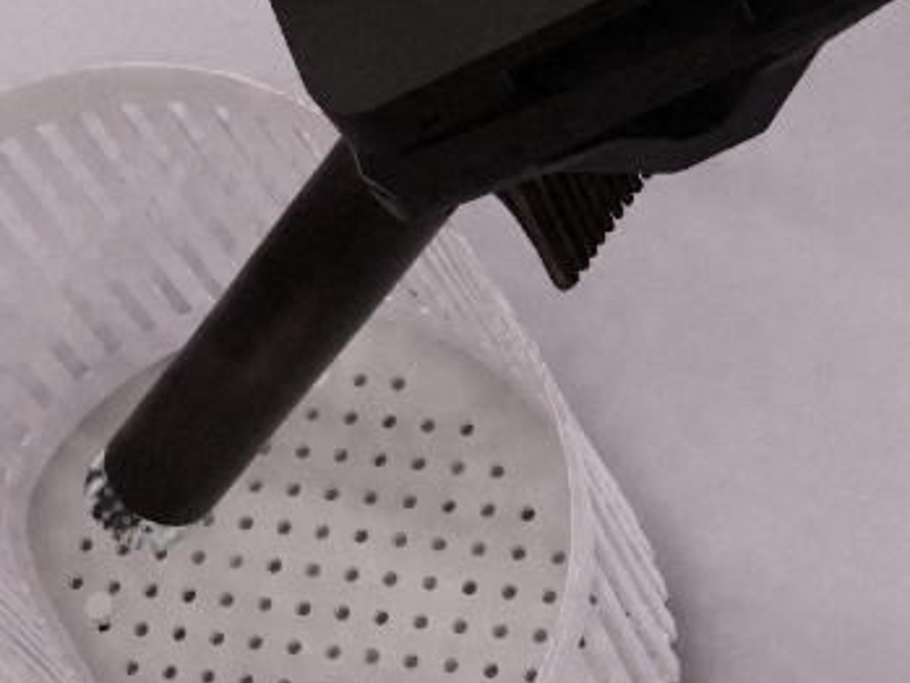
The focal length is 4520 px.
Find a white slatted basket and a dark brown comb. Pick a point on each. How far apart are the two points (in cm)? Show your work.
White slatted basket: at (43, 621), depth ≈ 75.0 cm
Dark brown comb: at (183, 444), depth ≈ 66.8 cm
Offset across the image ≈ 3.5 cm
Depth offset = 75.0 - 66.8 = 8.2 cm
Straight-line distance = sqrt(offset across the image^2 + depth offset^2) = sqrt(3.5^2 + 8.2^2) = 8.9 cm
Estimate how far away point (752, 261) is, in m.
0.741
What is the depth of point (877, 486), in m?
0.723
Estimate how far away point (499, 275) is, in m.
0.755
